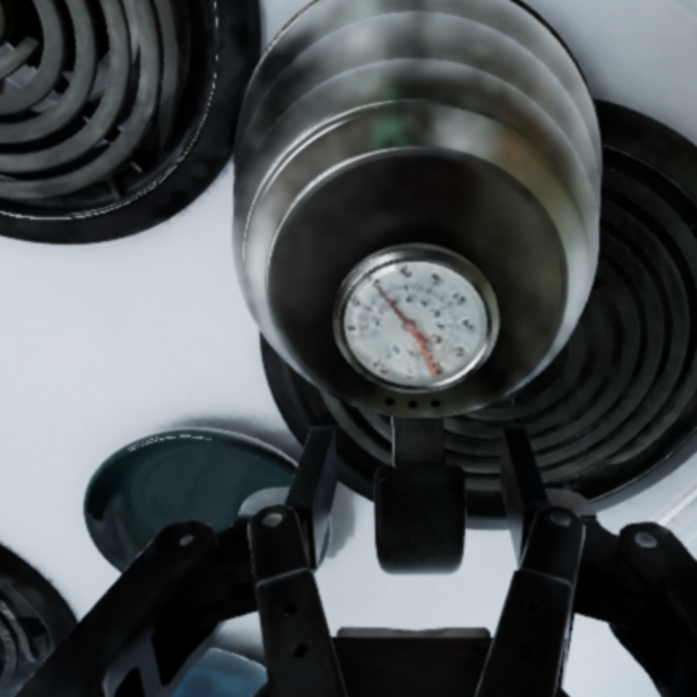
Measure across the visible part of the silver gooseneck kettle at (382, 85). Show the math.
Real size ≈ 11.1 cm
Edge pixels: (240, 109), (572, 53)
Apparent size = √((572 - 240)² + (109 - 53)²) = 337 px
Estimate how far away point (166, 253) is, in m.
0.253
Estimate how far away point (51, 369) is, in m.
0.281
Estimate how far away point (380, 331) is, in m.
0.118
